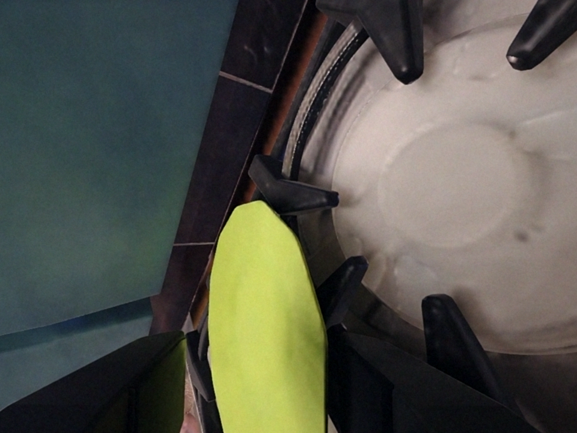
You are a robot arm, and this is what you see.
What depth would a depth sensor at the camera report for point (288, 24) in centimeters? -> 14 cm
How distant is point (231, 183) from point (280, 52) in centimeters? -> 9 cm
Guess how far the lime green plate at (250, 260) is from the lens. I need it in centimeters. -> 11 cm
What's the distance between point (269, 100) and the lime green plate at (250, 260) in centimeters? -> 11 cm
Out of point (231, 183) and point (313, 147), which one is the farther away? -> point (231, 183)
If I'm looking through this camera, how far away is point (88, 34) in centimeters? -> 8 cm
